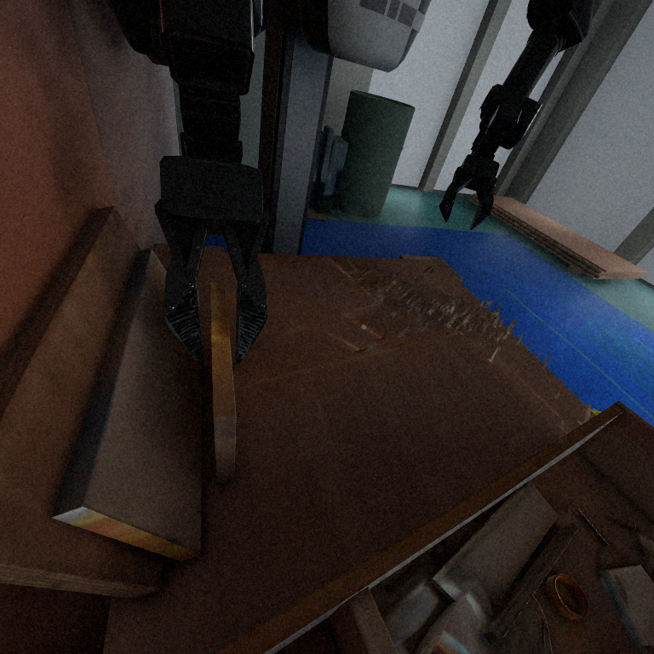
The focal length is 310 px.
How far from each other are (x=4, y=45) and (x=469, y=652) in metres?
0.473

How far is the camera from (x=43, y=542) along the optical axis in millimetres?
142

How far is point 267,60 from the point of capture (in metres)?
0.738

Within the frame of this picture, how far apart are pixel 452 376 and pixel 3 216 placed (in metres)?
0.486

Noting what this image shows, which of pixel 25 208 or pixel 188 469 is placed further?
pixel 188 469

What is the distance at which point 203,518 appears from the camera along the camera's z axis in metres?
0.262

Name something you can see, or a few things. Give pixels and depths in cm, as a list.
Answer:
- orange cylinder [559, 586]: 26.6 cm
- wooden offcut [223, 356]: 25.5 cm

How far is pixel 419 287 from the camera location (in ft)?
2.102

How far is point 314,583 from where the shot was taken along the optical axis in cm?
24.5

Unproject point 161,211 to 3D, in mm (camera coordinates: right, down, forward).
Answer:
(-138, -96, 256)

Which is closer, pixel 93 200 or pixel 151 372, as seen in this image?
pixel 151 372

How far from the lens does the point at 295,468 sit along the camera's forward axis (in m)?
0.309

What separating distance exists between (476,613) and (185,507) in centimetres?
23.7

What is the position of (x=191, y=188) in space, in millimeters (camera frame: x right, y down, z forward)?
(-109, -111, 247)

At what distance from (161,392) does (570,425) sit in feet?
1.707

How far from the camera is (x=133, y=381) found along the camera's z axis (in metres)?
0.223

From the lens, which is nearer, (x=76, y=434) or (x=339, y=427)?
(x=76, y=434)

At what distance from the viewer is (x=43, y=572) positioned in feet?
0.463
